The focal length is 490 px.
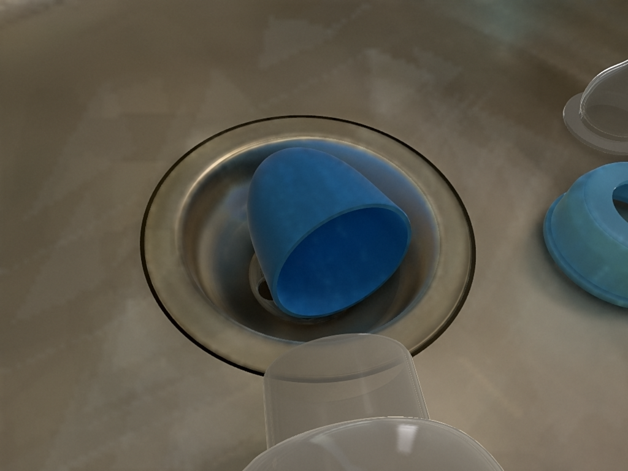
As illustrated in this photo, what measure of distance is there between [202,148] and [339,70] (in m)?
0.078

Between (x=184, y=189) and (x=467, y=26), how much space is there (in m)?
0.168

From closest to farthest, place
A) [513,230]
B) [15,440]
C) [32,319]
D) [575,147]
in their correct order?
1. [15,440]
2. [32,319]
3. [513,230]
4. [575,147]

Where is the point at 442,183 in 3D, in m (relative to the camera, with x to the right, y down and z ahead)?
(0.050, -0.020, 0.188)

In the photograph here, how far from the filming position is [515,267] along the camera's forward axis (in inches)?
6.51

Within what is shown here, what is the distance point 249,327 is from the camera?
6.86 inches

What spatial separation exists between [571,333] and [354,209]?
0.254ft

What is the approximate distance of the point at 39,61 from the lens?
0.211 metres

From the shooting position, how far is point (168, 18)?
0.783 ft

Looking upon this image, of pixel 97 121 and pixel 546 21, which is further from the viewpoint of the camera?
pixel 546 21

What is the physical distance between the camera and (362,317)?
0.601 ft

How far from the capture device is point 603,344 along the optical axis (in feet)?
0.485

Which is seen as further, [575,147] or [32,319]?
[575,147]

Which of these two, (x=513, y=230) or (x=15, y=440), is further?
(x=513, y=230)

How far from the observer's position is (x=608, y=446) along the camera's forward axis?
129 mm

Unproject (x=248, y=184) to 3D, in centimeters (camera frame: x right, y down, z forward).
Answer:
(-2.7, -2.1, 20.5)

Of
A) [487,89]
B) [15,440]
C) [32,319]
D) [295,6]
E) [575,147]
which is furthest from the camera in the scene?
[295,6]

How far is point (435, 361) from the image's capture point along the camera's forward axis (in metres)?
0.143

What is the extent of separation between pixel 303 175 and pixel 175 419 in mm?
82

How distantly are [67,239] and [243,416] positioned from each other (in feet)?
0.274

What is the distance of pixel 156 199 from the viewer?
17.5 centimetres

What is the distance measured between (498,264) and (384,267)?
40 millimetres

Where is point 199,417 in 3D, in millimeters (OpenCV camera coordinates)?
(-30, 48, 129)
